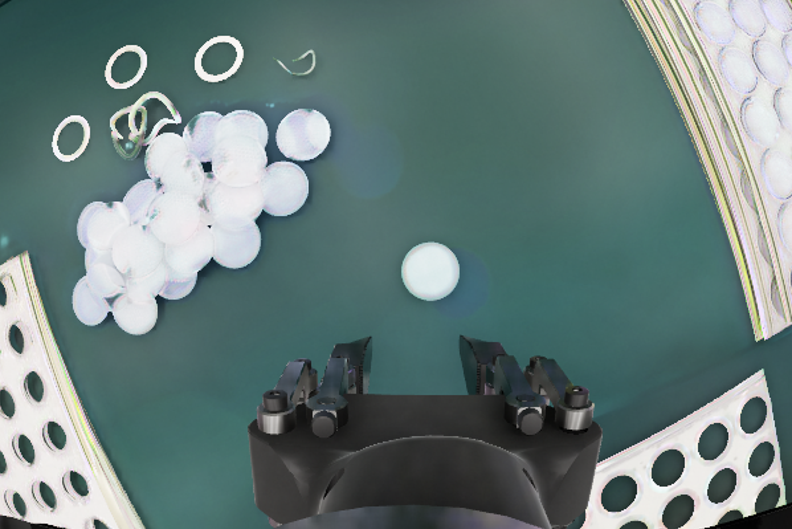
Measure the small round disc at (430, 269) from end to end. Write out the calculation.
True span ≈ 3.2 cm
Edge pixels: (430, 242), (430, 300)
Span in pixels = 300 - 242 = 58 px
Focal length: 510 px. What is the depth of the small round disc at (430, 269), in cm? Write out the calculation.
Depth = focal length × true span / span in pixels = 510 × 3.2 / 58 = 28.1 cm
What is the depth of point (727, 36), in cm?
25.0
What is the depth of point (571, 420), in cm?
11.6
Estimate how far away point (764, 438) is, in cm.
24.6
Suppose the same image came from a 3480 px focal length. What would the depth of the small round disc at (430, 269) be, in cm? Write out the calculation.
Depth = focal length × true span / span in pixels = 3480 × 3.2 / 58 = 192.0 cm
